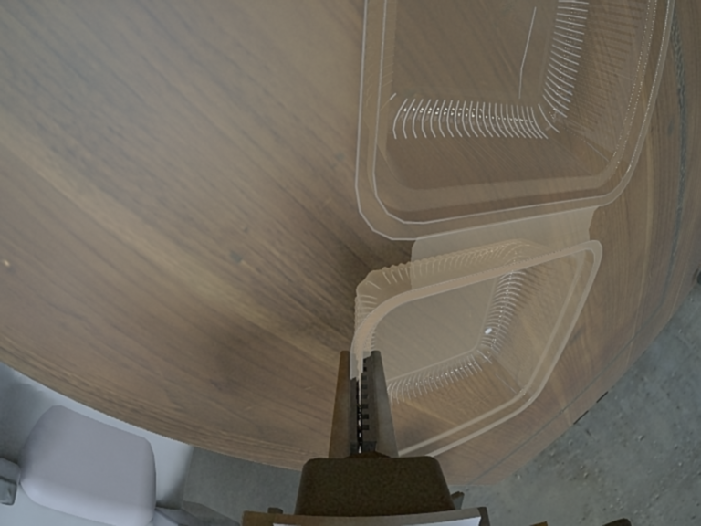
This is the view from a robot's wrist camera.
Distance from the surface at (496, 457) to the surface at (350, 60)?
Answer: ~0.576 metres
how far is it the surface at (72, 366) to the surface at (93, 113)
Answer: ~0.122 metres
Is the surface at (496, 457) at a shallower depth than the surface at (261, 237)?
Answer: No
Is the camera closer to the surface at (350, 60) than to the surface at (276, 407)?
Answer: Yes
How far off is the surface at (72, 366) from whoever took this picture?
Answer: ~0.133 metres
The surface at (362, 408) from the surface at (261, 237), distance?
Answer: ~0.075 metres
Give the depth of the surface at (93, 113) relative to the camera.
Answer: ~0.088 metres
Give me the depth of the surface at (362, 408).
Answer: ~0.106 metres
